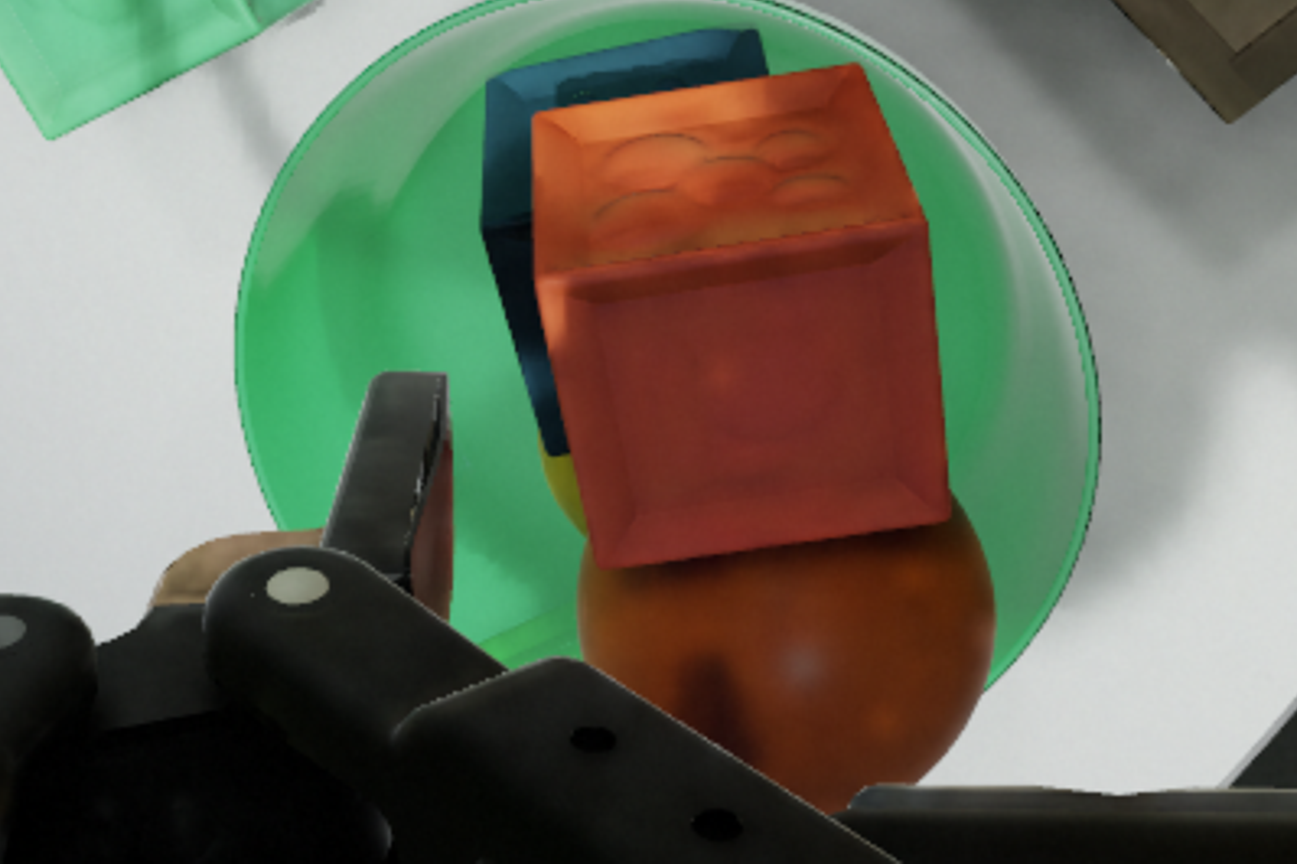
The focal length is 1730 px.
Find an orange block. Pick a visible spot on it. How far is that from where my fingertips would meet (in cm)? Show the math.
Where the fingertips would meet: pixel (890, 410), depth ≈ 17.2 cm
Orange block: pixel (786, 210), depth ≈ 25.0 cm
Forward = object depth − fingertip depth = 25.0 − 17.2 = 7.8 cm
Right of the fingertips ≈ 0.0 cm
Down from the fingertips ≈ -2.3 cm
Distance = √(forward² + right² + down²) = √(7.8² + 0.0² + (-2.3)²) = 8.1 cm
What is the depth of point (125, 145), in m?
0.398
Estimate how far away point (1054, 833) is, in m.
0.095
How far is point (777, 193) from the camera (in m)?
0.253
